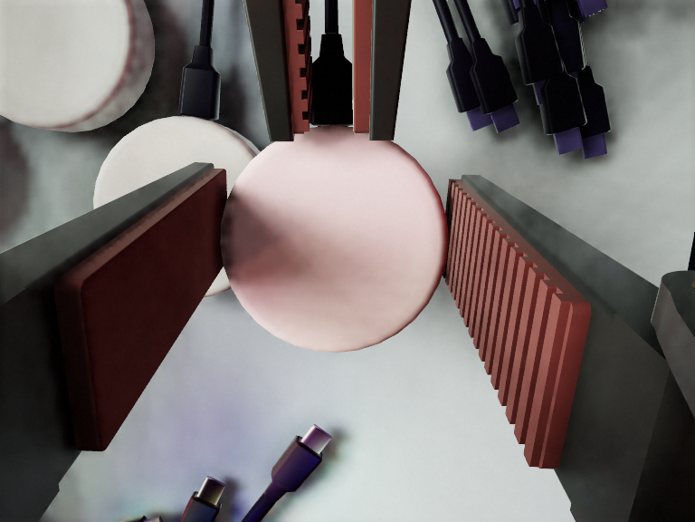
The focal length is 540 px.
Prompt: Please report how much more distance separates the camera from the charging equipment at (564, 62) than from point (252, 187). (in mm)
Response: 31 millimetres

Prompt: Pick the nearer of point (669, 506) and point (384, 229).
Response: point (669, 506)

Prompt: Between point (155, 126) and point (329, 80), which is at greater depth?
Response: point (155, 126)

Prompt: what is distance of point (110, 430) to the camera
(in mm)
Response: 64 millimetres

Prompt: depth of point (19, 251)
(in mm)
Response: 61 millimetres

